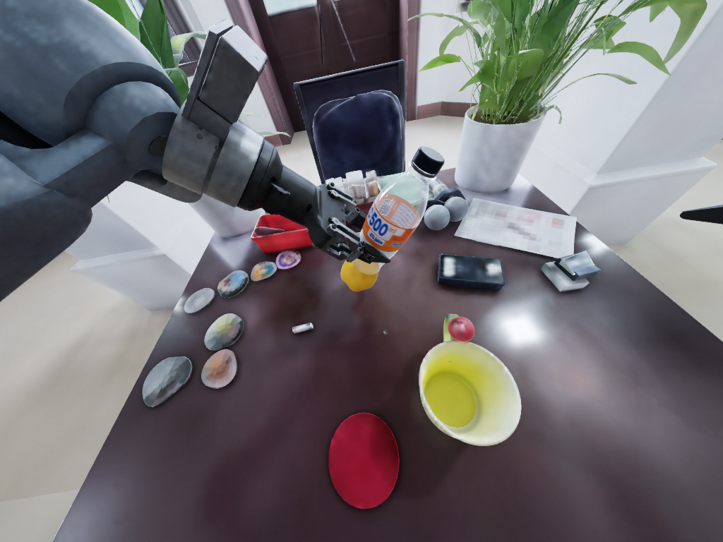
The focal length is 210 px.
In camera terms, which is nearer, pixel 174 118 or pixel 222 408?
pixel 174 118

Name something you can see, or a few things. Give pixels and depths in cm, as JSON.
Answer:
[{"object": "black rectangular container", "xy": [478, 272], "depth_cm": 37.9}, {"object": "clear bottle", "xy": [383, 223], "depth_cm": 25.1}, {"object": "potted plant", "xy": [491, 130], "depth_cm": 44.3}, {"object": "grey round coaster", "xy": [162, 378], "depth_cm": 36.2}, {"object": "pale yellow cup", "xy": [464, 399], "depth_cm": 28.0}, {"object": "white printed paper", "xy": [536, 233], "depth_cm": 44.1}]

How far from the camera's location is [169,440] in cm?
30.6

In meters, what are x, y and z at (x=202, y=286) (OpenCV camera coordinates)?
(-0.374, 0.037, 0.493)

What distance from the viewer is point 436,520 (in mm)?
222

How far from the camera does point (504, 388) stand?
8.79 inches

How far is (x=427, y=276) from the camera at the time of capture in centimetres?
41.6

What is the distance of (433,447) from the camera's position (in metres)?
0.259

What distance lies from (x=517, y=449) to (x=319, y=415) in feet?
0.815

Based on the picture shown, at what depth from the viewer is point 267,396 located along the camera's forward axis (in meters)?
0.323

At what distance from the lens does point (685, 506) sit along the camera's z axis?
20.5 centimetres

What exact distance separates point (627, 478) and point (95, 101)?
0.553m

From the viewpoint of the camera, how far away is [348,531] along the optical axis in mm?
227

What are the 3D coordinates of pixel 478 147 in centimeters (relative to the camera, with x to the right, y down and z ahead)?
(26.8, -28.2, 48.1)

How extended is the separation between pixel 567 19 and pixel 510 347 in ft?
1.715

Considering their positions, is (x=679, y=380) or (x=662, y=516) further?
(x=679, y=380)

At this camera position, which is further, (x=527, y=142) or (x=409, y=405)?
(x=527, y=142)

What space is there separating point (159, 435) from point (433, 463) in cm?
39.1
